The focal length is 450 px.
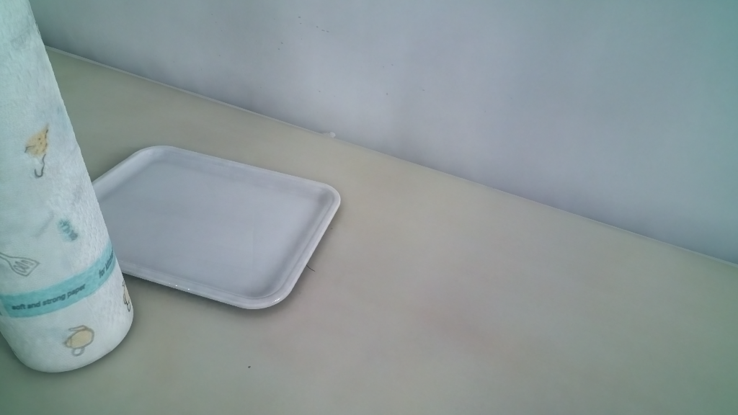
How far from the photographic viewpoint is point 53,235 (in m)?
0.269

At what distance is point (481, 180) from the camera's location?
0.579 metres

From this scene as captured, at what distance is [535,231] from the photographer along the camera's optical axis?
513 mm

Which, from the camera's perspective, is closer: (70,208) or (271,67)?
(70,208)

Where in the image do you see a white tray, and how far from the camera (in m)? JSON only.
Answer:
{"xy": [232, 246], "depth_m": 0.441}

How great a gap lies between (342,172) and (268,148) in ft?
0.369

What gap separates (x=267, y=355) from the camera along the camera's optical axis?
13.82 inches

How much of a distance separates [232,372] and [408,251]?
209 mm

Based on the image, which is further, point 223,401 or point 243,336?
point 243,336

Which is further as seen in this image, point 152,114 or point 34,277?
point 152,114

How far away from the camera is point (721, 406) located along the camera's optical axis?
0.354 metres

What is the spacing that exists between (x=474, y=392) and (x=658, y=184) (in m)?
0.326

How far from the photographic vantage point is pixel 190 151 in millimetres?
553

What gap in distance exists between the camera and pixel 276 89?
642 millimetres

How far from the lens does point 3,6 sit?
8.35 inches

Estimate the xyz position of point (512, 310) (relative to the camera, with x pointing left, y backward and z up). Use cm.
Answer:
(-13.3, -41.3, -9.6)

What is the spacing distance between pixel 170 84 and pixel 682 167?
721mm

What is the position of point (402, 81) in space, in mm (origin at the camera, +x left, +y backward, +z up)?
(-42, -555, 156)
